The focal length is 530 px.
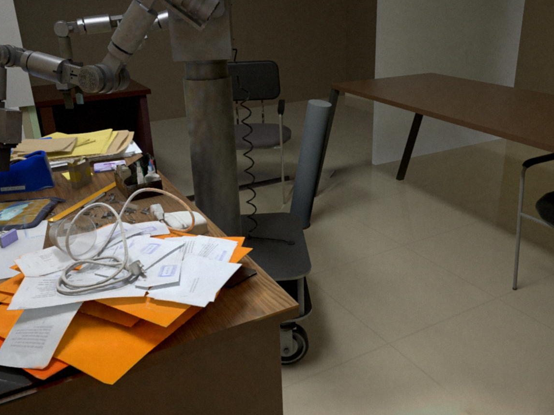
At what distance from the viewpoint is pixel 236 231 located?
186.3cm

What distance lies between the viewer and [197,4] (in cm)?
122.4

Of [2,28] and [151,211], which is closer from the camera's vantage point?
[151,211]

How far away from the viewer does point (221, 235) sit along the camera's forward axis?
47.84 inches

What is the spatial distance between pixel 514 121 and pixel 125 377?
73.13 inches

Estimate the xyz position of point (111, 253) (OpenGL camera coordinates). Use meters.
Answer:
(-0.314, -0.087, -0.998)

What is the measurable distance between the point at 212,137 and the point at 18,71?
5.232 ft

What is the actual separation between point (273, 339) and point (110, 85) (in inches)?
30.90

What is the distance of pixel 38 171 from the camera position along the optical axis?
1.53 metres

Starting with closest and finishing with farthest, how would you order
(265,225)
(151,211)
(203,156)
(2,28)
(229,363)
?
(229,363)
(151,211)
(203,156)
(265,225)
(2,28)

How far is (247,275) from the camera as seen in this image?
3.375 feet

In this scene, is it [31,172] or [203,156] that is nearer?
[31,172]

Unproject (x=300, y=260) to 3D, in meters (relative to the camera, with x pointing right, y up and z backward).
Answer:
(0.078, -0.182, -1.791)

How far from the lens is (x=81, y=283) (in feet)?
2.94

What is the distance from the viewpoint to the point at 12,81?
2722 millimetres

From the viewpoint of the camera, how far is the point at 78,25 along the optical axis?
191.4 cm

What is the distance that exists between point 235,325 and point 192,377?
0.411 ft
